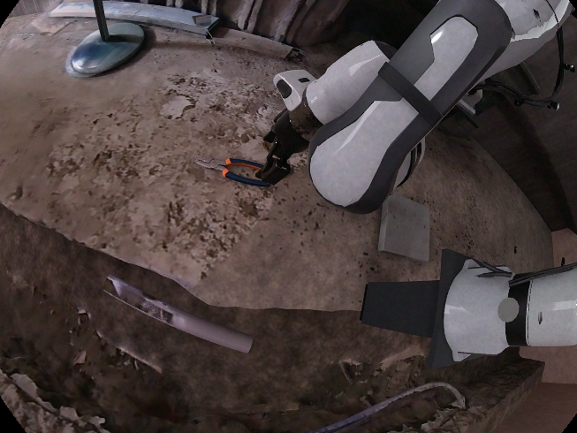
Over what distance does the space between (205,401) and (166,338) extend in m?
0.360

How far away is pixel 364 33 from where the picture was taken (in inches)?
28.37

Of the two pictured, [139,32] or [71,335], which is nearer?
[139,32]

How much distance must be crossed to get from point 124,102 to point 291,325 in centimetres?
102.3

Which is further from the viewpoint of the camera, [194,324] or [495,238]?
[495,238]

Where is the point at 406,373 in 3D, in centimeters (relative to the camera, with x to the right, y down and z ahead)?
(72.0, 97.1, 112.5)

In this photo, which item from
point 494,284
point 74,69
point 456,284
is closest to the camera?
point 494,284

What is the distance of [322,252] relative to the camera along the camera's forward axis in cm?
59.6

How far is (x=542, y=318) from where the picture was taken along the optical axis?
15.6 centimetres

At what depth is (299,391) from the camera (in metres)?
0.873

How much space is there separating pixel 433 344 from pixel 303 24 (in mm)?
963

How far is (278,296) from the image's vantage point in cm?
53.5

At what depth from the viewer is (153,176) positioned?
0.498 meters

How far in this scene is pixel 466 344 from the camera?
264 millimetres

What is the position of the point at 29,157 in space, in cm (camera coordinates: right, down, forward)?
(-72.9, -15.8, 37.0)

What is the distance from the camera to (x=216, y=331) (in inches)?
21.41

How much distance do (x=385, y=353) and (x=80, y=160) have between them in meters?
1.501
